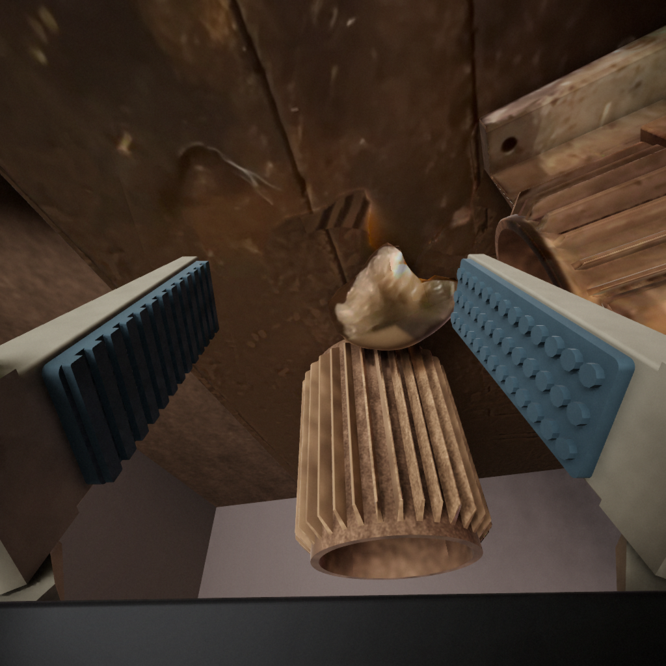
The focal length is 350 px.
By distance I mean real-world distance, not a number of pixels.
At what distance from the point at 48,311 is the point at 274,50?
5.678 ft

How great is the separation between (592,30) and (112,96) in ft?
0.99

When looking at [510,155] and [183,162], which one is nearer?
[510,155]

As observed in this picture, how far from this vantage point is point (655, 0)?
0.667 ft

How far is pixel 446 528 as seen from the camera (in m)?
0.26

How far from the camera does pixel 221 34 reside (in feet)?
0.69

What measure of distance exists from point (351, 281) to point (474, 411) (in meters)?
0.30

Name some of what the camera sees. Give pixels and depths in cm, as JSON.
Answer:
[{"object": "brown ribbed cylinder", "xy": [426, 518], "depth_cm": 25.5}]

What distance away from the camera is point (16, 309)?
4.865 feet

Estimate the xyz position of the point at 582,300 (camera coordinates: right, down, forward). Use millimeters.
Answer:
(41, -5, 58)

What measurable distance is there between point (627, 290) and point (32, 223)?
63.51 inches

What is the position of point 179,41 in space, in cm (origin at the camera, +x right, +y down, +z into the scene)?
(-9.2, -17.5, 21.2)

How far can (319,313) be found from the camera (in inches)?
14.46

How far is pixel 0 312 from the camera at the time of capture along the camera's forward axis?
1.49 meters

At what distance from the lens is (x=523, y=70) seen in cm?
22.5

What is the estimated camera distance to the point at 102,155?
0.26 metres

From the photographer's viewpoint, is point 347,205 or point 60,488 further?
point 347,205
